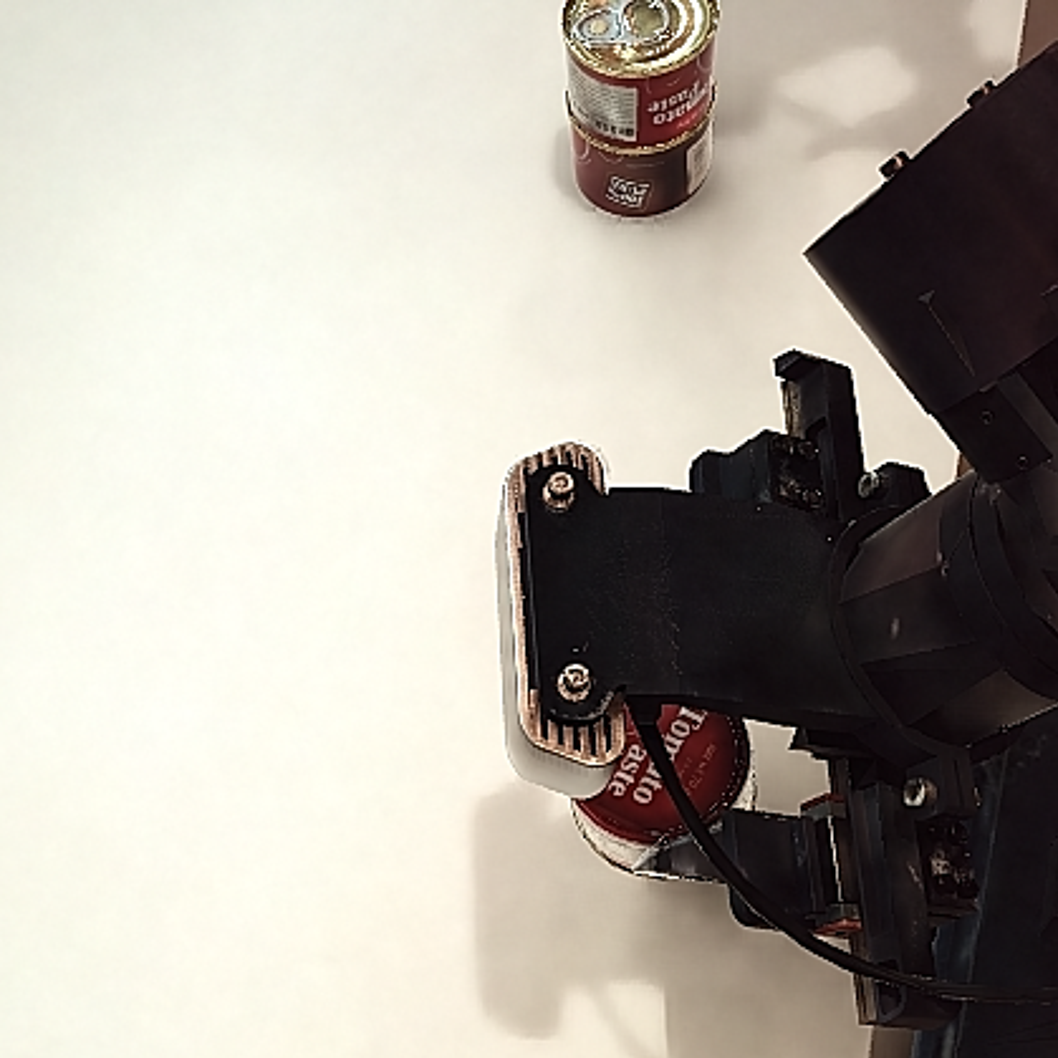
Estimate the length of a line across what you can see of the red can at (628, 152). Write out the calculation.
Real size ≈ 5.1 cm
Opposite edges: (573, 155), (711, 148)
Apparent size = √((711 - 573)² + (155 - 148)²) = 138 px
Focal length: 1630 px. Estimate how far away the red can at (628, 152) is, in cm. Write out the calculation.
Depth = focal length · real size / apparent size = 1630 · 5.1 / 138 = 60.2 cm
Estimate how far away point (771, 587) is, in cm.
36.2
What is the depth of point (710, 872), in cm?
41.6
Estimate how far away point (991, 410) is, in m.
0.31
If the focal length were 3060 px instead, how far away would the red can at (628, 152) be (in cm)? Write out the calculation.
Depth = focal length · real size / apparent size = 3060 · 5.1 / 138 = 113.1 cm
